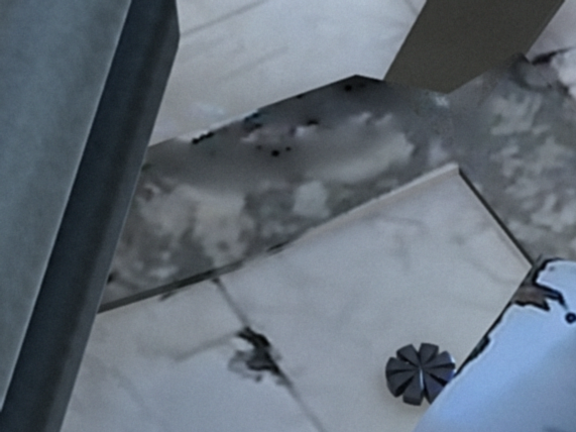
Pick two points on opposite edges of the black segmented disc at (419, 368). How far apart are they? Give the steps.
Actual size ≈ 3.3 cm
Edge pixels: (398, 396), (437, 345)
Size in pixels = √((437 − 398)² + (396 − 345)²) = 64 px
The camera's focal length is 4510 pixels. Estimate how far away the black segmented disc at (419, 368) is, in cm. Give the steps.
Distance = focal length × actual size / size in pixels = 4510 × 3.3 / 64 = 232.5 cm
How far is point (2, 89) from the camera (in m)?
2.025
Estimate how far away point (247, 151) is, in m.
2.239
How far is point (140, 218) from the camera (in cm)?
221.4
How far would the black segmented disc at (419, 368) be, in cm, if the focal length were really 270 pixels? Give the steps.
Distance = focal length × actual size / size in pixels = 270 × 3.3 / 64 = 13.9 cm
